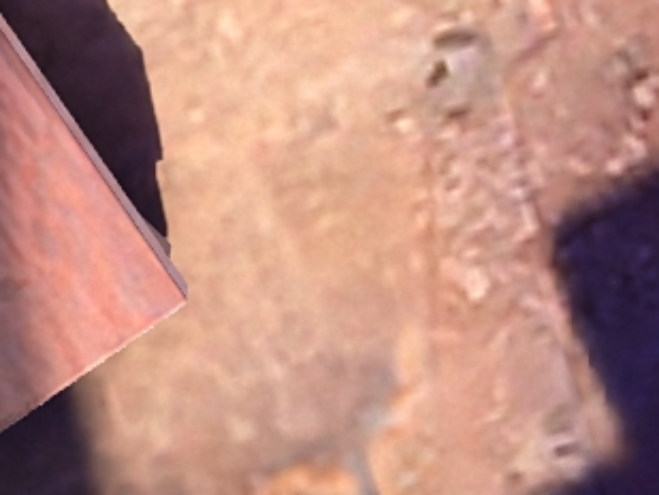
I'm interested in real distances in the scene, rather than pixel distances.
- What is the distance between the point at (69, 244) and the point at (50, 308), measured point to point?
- 1.0 cm
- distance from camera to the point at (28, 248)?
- 17.5 cm
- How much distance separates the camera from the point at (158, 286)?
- 17.7 cm
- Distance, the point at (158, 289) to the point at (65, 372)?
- 1.8 cm
